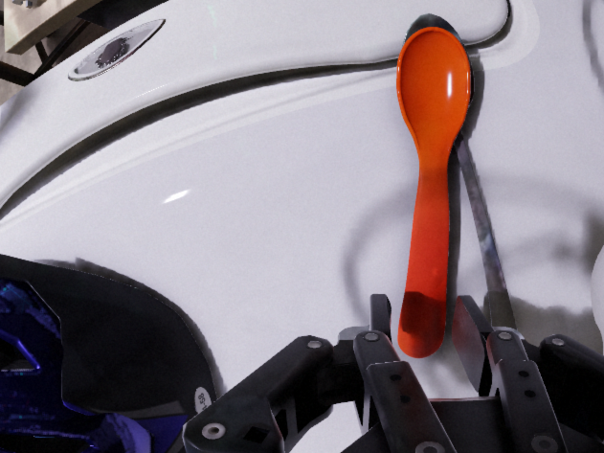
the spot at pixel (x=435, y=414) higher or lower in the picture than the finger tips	Lower
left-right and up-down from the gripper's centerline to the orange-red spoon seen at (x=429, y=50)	0.6 cm to the right, 12.0 cm up
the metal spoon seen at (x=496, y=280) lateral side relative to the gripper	Right
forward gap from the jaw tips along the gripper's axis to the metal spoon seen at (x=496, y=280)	2.4 cm
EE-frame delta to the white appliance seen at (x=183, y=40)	13.9 cm to the left, 14.6 cm up, 7.3 cm forward
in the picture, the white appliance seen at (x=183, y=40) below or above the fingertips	Above
